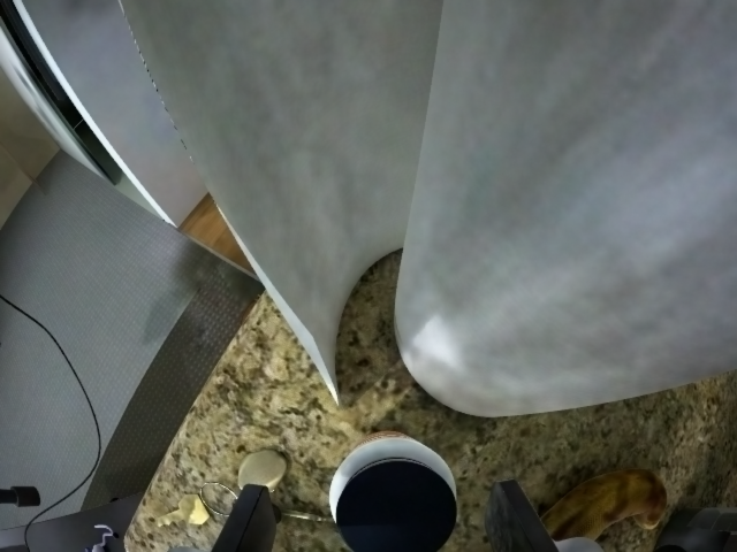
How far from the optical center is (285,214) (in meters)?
0.095

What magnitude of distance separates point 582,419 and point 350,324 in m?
0.184

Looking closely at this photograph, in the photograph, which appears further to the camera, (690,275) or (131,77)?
(131,77)

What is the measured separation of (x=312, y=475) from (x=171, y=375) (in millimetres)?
1280

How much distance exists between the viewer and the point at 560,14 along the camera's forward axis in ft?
0.075

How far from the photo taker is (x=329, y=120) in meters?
0.102

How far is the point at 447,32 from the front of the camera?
49 millimetres

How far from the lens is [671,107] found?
0.059 ft

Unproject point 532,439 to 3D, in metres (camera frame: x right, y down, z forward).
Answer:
(0.111, 0.111, 0.177)

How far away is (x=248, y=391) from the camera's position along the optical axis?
198 millimetres

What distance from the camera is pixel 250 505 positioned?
0.210ft

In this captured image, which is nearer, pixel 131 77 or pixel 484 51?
pixel 484 51

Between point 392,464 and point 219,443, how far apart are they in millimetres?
154

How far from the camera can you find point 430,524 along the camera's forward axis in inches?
3.08

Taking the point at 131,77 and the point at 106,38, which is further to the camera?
the point at 131,77

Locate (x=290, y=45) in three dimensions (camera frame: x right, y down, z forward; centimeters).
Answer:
(-2.0, -5.9, 6.6)

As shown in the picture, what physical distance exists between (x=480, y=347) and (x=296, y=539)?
0.181 metres
